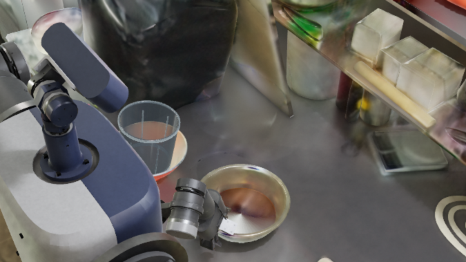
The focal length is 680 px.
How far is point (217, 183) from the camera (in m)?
1.70
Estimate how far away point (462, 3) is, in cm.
130.0
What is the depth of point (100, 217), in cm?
86.9
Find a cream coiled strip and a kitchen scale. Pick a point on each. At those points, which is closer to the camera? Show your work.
Cream coiled strip: at (449, 238), depth ≈ 165.5 cm
Kitchen scale: at (429, 156), depth ≈ 182.6 cm
Compare the depths: 165.5 < 182.6
Closer: cream coiled strip
